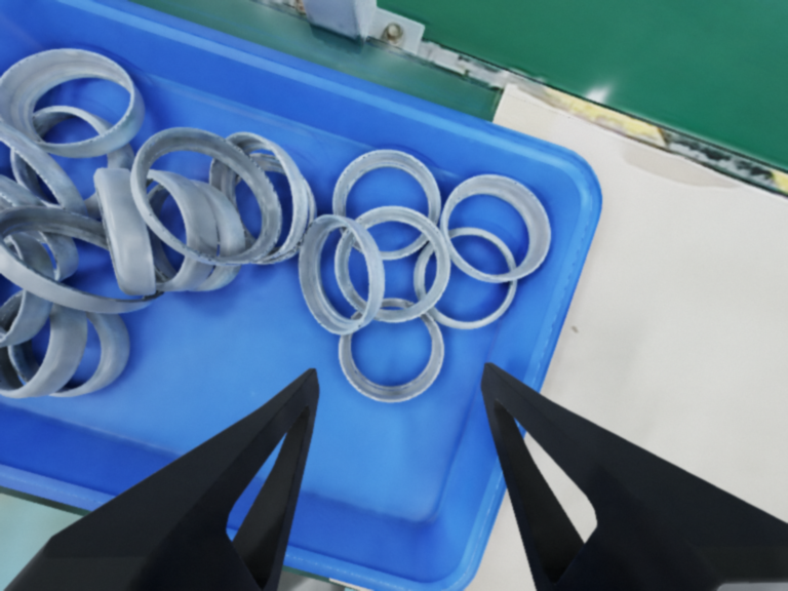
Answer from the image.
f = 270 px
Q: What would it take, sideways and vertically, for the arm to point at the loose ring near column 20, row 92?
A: 194 millimetres left, 114 millimetres up
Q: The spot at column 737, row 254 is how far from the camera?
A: About 166 millimetres
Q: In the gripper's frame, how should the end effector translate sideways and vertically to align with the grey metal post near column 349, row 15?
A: 24 millimetres left, 147 millimetres up
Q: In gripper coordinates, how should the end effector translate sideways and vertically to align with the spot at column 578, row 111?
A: 109 millimetres right, 109 millimetres up
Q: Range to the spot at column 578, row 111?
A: About 159 millimetres
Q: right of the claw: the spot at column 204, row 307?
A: No
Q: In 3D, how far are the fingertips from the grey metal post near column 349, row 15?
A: About 177 millimetres
